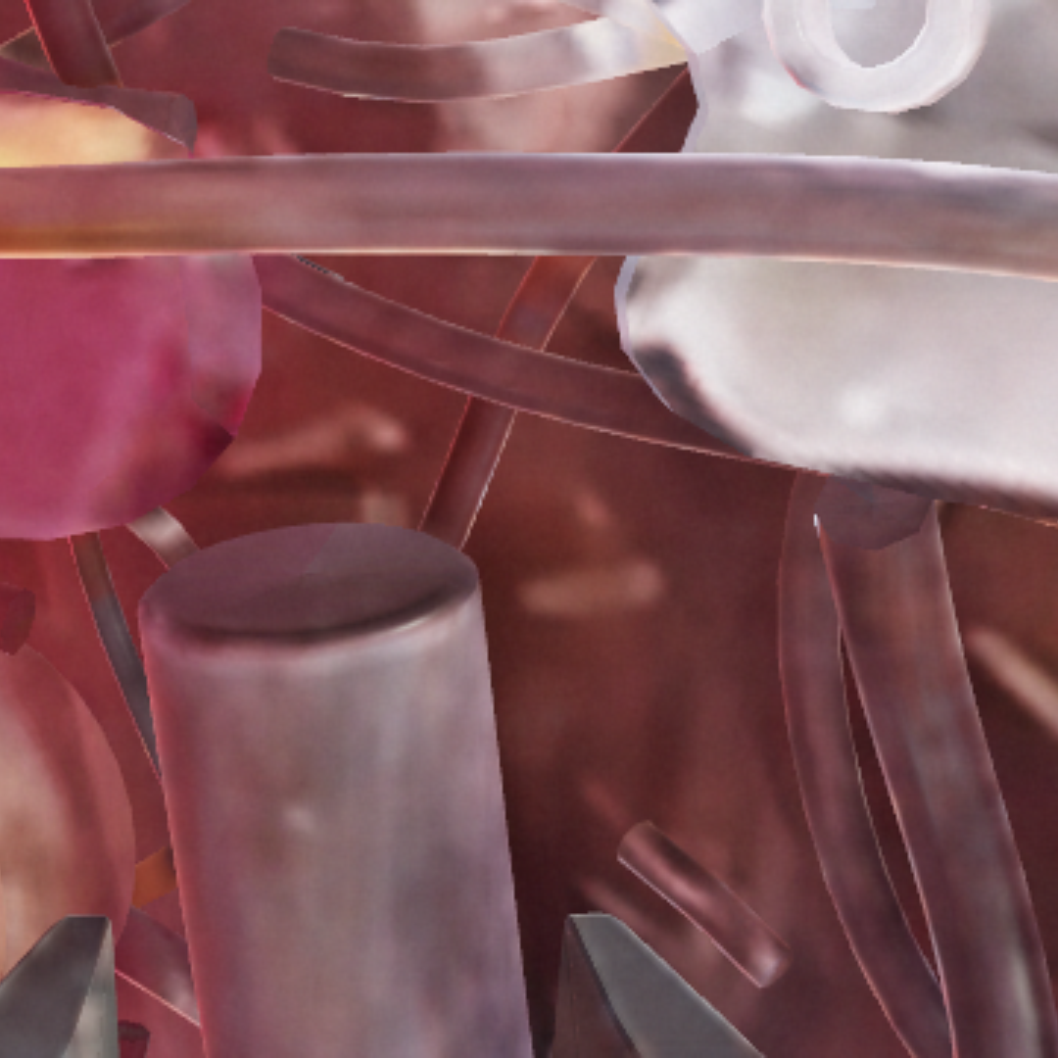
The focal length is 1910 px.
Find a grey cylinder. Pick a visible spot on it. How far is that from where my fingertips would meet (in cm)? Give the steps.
Where the fingertips would meet: pixel (337, 996), depth ~ 11.5 cm
Grey cylinder: pixel (395, 780), depth ~ 11.7 cm
Ahead = object depth - fingertip depth = 11.7 - 11.5 = 0.2 cm
Right of the fingertips ~ 0.4 cm
Down from the fingertips ~ -1.3 cm
Distance = sqrt(ahead**2 + right**2 + down**2) = sqrt(0.2**2 + 0.4**2 + (-1.3)**2) = 1.4 cm
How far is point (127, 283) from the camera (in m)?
0.11
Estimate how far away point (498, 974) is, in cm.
12.4
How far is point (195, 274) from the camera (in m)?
0.11
